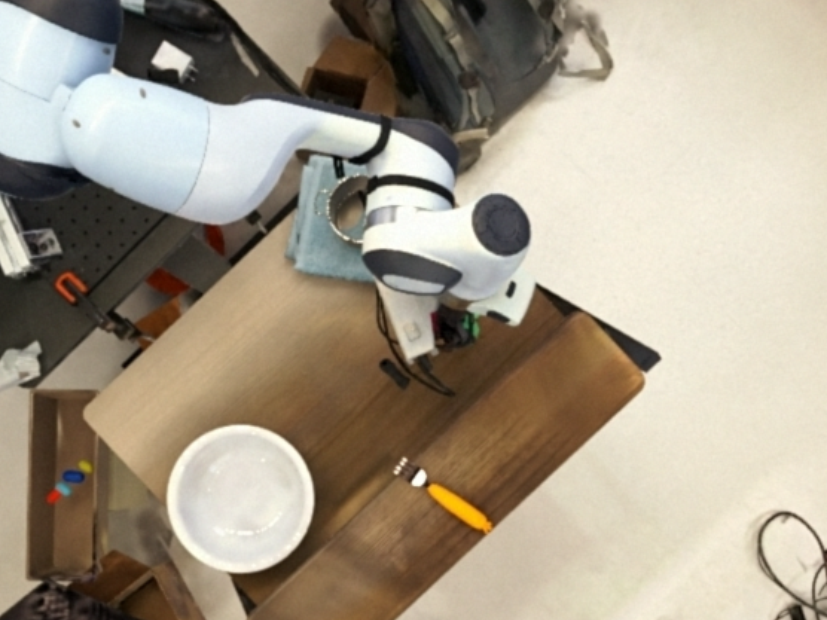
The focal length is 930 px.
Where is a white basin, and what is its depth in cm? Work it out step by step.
Pixel: (229, 504)
Edges: (166, 498), (313, 498)
Size in the image = 313 - 166 = 147 px
True size: about 21.0 cm
Distance = focal length * true size / size in the image = 930 * 21.0 / 147 = 132.9 cm
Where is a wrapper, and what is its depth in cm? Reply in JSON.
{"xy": [12, 366], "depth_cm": 134.2}
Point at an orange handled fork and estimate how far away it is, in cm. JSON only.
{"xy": [455, 504], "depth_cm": 123.4}
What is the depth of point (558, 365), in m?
1.248
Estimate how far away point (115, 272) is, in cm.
136.2
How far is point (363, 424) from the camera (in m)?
1.385
